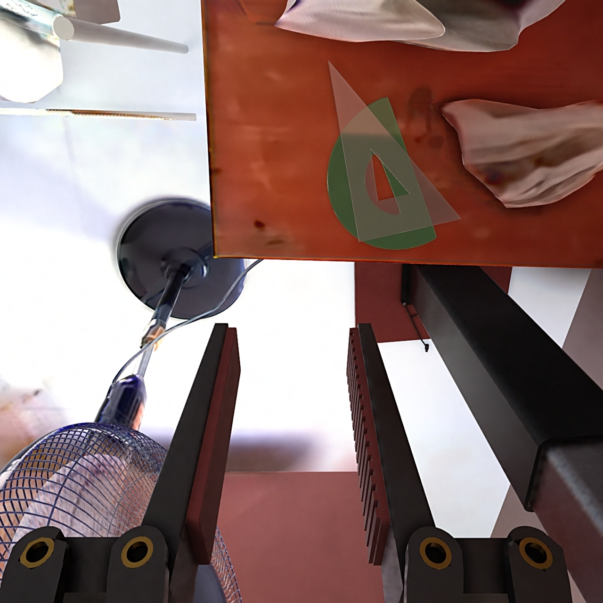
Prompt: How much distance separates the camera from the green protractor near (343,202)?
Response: About 0.302 m.

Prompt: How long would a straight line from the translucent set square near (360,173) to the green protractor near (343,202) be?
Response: About 0.022 m apart.

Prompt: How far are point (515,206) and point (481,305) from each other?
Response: My estimate is 0.734 m.

